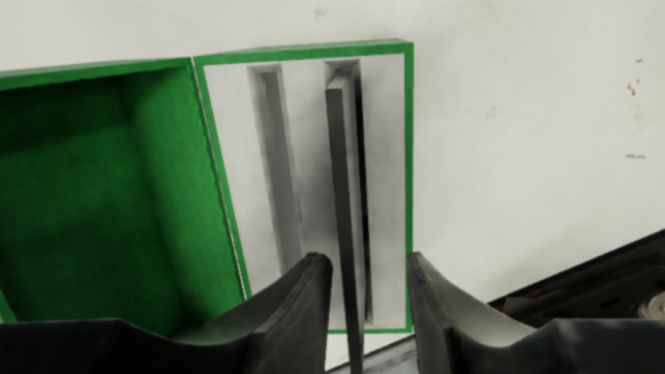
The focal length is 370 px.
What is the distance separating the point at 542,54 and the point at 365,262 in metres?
0.16

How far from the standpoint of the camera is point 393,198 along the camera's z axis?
0.16 meters

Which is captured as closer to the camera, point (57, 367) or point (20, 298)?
point (57, 367)

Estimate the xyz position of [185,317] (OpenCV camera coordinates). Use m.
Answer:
(-0.082, 0.074, 0.214)

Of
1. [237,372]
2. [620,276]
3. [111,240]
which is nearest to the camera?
[237,372]

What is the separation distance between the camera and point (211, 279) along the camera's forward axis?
192 mm

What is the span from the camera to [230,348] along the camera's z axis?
62 millimetres

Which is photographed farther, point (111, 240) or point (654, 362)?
point (111, 240)

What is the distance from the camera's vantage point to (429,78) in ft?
0.75

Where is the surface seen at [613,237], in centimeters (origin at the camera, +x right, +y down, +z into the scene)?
(20.3, 3.6, 25.6)

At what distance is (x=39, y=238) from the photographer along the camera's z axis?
14.6cm

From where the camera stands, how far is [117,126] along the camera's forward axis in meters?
0.17

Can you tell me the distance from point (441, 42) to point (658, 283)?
0.23m

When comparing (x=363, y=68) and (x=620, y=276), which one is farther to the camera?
(x=620, y=276)

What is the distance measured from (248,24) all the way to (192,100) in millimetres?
99

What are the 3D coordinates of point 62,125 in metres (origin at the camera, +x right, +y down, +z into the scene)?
(-0.103, -0.023, 0.150)

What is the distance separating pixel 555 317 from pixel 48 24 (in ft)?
1.28

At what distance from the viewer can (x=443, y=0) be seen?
0.21 m

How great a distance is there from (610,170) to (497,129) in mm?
83

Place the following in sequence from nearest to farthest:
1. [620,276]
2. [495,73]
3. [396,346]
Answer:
[495,73]
[620,276]
[396,346]

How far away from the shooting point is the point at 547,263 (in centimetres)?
27.0

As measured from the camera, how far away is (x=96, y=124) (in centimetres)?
16.2

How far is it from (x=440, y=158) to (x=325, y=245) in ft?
0.38
